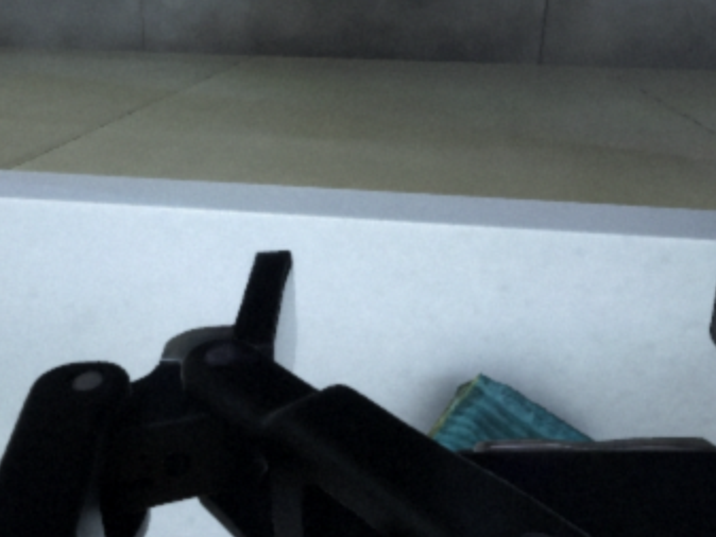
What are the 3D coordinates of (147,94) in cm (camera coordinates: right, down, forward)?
(-20.5, -17.0, 74.2)

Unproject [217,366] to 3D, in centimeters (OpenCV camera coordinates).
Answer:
(-2.0, 1.4, 11.1)

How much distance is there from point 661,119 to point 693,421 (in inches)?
15.42

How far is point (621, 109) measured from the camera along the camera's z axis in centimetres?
73.4

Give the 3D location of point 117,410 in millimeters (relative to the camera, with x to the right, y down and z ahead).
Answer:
(-33, 19, 105)

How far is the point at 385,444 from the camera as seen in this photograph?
0.292 feet

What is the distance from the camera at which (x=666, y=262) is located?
0.340m

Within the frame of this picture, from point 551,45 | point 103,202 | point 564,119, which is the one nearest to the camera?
point 103,202

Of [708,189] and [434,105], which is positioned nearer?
[708,189]

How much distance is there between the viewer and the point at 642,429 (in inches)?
14.53

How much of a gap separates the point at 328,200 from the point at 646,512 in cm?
29.1

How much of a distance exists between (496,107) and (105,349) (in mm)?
468

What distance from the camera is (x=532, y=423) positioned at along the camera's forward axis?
35.2 centimetres

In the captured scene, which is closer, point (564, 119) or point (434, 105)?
point (564, 119)

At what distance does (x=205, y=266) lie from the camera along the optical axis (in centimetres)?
36.1

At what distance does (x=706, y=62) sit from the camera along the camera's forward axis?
1.115 meters

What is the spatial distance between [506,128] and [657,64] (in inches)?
23.80

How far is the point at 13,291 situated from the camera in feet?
1.231

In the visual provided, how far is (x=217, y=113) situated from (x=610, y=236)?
0.407 metres

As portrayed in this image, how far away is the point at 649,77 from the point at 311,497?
0.979 m

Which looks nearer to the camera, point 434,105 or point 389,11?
point 434,105

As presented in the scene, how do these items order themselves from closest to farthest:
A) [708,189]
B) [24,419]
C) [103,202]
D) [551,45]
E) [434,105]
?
[24,419], [103,202], [708,189], [434,105], [551,45]

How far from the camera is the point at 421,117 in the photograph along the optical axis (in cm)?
66.3
